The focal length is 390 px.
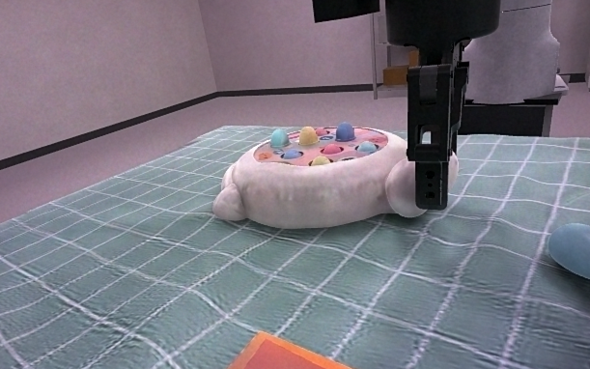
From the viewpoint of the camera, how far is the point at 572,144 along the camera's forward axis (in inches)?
17.11

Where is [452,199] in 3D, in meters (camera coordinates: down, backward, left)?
(0.015, -0.371, -0.149)

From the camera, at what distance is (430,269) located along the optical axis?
0.27m

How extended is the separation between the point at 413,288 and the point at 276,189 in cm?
14.5

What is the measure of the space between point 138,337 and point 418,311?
0.17m

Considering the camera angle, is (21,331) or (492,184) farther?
(492,184)

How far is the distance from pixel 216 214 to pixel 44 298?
0.16 metres

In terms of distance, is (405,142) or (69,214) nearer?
(405,142)

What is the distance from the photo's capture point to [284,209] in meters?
0.34

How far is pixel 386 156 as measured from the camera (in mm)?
360

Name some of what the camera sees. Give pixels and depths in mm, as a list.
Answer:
- white mole toy (287,176): 350 mm

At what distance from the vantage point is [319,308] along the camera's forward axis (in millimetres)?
250

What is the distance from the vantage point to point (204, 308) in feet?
0.84

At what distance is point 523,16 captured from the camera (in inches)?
24.19

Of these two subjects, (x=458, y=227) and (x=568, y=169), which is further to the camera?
(x=568, y=169)

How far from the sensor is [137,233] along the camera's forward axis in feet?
1.29

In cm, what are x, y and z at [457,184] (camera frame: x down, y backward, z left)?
(0.0, -39.7, -16.4)
